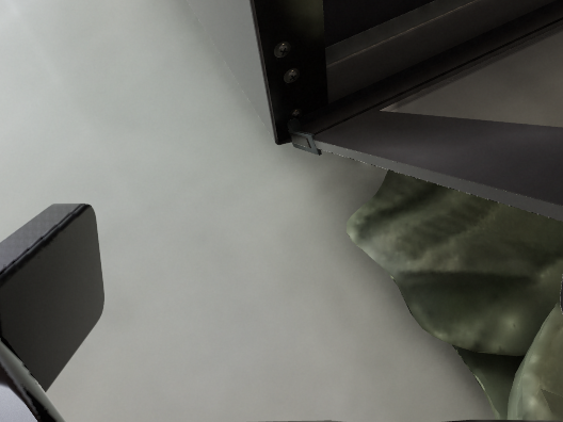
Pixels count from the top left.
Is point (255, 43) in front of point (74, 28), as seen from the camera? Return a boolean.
True
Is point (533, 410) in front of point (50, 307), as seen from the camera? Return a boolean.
False
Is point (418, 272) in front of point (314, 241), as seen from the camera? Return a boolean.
True
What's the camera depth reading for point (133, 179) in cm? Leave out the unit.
25.6
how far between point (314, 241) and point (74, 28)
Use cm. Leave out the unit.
17.3
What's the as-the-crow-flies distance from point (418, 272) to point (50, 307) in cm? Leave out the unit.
14.0
